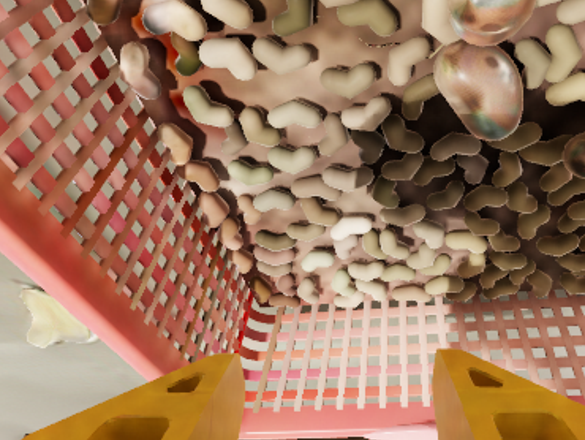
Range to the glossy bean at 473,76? 12.5 cm or so.
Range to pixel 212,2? 12.9 cm or so.
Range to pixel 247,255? 23.0 cm or so.
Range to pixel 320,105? 16.5 cm or so.
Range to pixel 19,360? 41.1 cm or so.
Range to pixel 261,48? 14.3 cm or so.
